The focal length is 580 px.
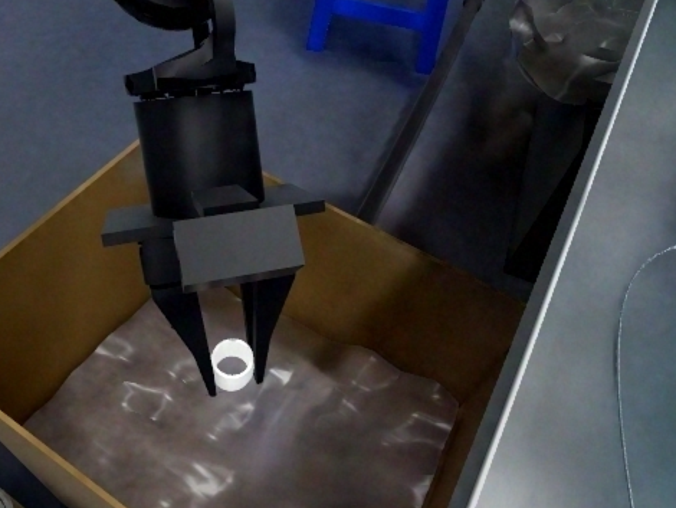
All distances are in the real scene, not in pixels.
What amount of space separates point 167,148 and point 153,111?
17 mm

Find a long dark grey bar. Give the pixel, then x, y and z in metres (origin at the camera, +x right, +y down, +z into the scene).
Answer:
(402, 146), at (0.142, -0.242, 1.302)

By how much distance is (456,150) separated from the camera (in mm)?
1382

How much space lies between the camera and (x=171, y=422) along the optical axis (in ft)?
2.137

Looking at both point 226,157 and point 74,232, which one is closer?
point 226,157

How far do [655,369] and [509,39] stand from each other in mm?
1692

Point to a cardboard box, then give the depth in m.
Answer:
[52, 300], 0.555 m

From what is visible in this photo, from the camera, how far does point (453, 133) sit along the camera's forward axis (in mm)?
1419

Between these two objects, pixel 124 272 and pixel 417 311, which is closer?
pixel 417 311

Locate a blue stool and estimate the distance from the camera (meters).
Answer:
[432,30], 1.460 meters

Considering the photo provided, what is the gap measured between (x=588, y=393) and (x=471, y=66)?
153.9 centimetres

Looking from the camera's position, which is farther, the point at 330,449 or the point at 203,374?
the point at 330,449

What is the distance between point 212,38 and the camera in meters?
0.233

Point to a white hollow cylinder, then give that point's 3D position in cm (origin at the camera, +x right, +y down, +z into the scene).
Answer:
(220, 353), at (-6.5, 5.5, 31.6)

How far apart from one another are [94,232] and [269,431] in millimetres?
292

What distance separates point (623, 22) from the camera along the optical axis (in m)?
1.023

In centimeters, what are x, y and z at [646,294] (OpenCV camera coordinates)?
(11.3, 1.5, 22.0)

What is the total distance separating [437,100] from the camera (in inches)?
58.68

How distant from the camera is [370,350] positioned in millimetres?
682

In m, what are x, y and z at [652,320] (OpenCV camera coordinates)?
(0.112, 0.024, 0.213)

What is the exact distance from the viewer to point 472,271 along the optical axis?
1169 mm
